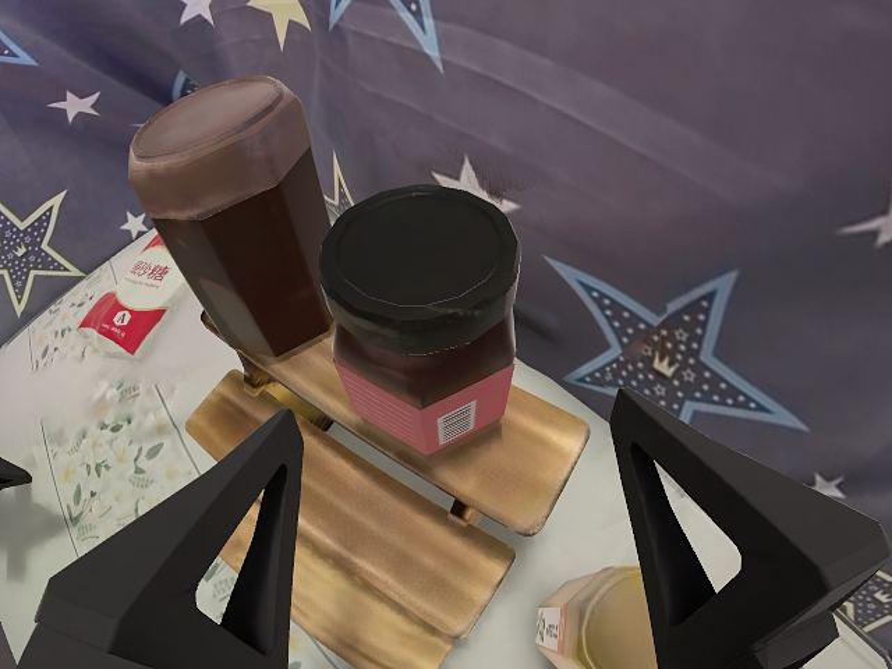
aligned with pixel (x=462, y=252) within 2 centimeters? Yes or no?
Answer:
no
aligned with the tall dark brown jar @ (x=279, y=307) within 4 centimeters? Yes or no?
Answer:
no
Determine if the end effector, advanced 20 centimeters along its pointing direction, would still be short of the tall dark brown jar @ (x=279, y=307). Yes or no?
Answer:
no
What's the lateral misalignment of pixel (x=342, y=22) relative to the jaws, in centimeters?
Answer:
I'd say 6.3 centimeters to the left.
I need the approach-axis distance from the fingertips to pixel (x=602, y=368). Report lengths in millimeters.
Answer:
About 158 millimeters, forward only.
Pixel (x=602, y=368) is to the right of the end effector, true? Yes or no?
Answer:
yes
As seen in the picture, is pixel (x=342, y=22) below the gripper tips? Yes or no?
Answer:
No.
